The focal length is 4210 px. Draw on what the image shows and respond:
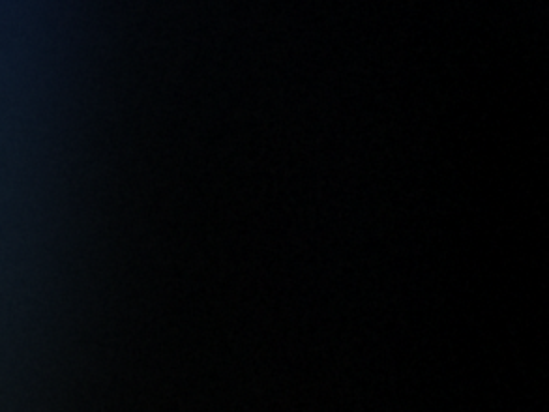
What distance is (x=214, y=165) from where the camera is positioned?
5.693 ft

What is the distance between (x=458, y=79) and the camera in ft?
5.622

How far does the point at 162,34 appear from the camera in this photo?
173.0 centimetres

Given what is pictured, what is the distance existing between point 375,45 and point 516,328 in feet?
0.425

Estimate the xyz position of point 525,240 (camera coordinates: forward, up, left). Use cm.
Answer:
(172.0, -1.4, -10.2)

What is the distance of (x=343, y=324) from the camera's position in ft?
5.703

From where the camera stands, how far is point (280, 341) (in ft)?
5.720

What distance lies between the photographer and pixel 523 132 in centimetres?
171.3

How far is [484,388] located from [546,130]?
11.1 cm

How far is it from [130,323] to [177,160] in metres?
0.072

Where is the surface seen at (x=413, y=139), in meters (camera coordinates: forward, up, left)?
(1.721, 0.027, -0.057)

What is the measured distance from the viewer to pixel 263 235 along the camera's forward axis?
5.699ft

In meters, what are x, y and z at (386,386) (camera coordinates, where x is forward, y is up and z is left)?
(1.740, -0.075, -0.046)

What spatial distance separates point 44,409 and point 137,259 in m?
0.077

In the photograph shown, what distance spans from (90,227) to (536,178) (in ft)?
0.613

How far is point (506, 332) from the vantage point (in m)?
1.728

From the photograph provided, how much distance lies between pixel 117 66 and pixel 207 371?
0.436 ft

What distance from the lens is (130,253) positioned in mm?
1747
